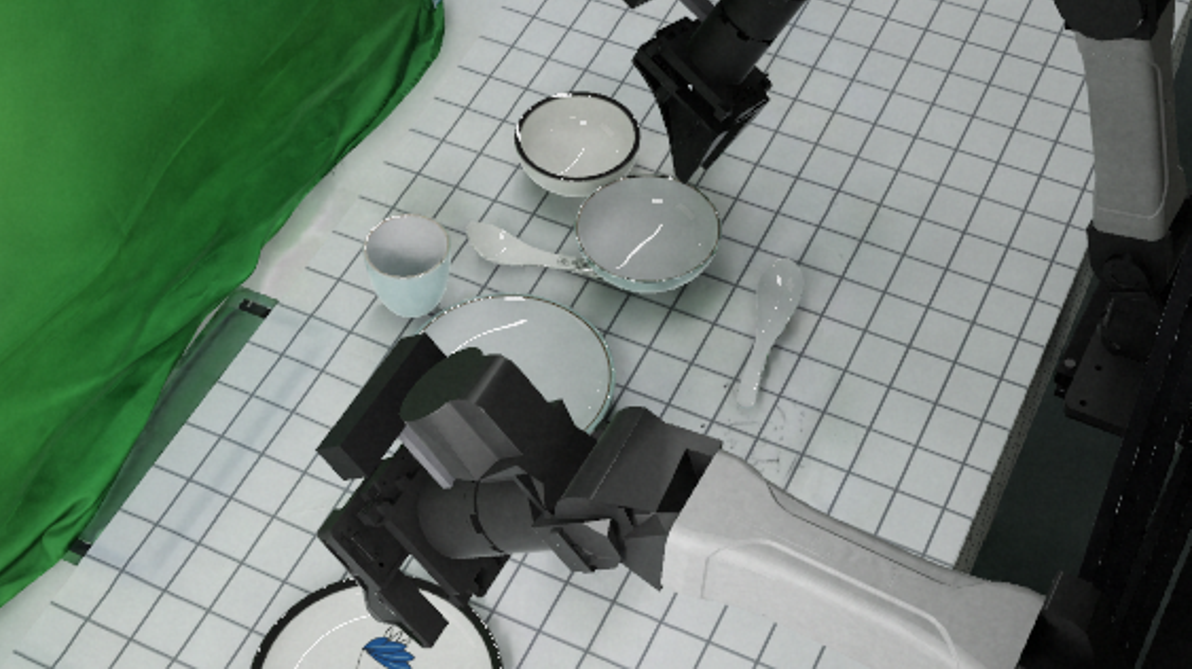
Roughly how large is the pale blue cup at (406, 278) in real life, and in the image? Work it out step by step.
Physical size ≈ 8.7 cm
Edge pixels: (406, 214), (406, 317)
Size in the image = 317 - 214 = 103 px
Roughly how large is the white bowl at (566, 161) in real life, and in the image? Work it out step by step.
Physical size ≈ 11.1 cm
Edge pixels: (514, 143), (639, 143)
Size in the image = 639 - 514 = 125 px
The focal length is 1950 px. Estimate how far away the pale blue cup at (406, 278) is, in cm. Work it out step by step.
Depth = focal length × physical size / size in the image = 1950 × 8.7 / 103 = 164.7 cm
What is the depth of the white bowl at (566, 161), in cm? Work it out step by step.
Depth = focal length × physical size / size in the image = 1950 × 11.1 / 125 = 173.2 cm
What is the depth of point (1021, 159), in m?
1.778
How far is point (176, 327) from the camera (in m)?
1.632
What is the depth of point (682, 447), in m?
1.021
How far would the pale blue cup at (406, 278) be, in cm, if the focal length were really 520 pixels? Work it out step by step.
Depth = focal length × physical size / size in the image = 520 × 8.7 / 103 = 43.9 cm
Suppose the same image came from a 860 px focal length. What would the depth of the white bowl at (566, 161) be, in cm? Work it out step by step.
Depth = focal length × physical size / size in the image = 860 × 11.1 / 125 = 76.4 cm
